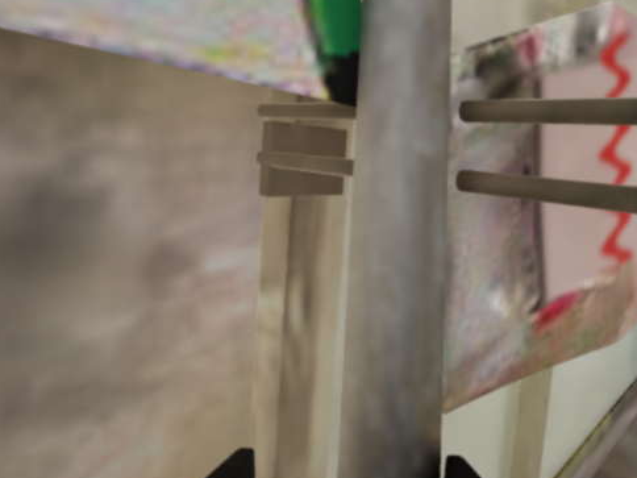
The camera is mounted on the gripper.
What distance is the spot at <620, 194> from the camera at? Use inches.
Approx. 3.2 inches
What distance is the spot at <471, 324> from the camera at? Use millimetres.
Approx. 114 millimetres
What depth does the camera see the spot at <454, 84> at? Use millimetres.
Approx. 101 millimetres
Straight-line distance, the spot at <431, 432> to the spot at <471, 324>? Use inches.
Approx. 1.2 inches
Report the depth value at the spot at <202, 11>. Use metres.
Approx. 0.077 metres
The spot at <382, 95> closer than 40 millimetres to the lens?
No
